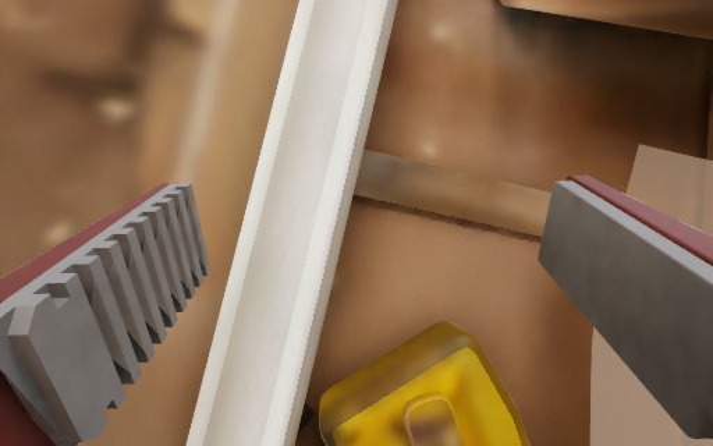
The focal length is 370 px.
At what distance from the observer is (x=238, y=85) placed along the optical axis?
14.2 cm

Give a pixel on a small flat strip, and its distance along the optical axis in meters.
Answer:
(478,193), 0.144 meters

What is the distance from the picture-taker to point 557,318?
14.7cm

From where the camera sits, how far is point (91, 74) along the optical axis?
0.453 feet

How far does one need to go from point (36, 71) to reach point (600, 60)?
22.3cm

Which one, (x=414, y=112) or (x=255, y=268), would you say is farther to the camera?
(x=414, y=112)

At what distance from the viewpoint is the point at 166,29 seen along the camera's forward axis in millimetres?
141

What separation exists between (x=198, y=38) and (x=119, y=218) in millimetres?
113

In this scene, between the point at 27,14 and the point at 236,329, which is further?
the point at 27,14

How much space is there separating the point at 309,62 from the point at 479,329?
11.4cm

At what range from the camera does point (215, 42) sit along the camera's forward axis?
0.468 ft

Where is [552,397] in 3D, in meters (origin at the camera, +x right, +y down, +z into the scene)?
(0.077, 0.069, 0.145)

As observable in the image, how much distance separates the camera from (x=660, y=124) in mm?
156

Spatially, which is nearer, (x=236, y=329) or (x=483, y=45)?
(x=236, y=329)

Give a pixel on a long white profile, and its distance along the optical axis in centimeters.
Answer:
(238, 381), 9.9 centimeters

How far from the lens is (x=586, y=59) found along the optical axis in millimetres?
155

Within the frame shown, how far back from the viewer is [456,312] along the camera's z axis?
144mm

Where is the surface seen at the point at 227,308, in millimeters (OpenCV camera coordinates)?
(-35, 23, 101)

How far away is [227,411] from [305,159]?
7.1cm
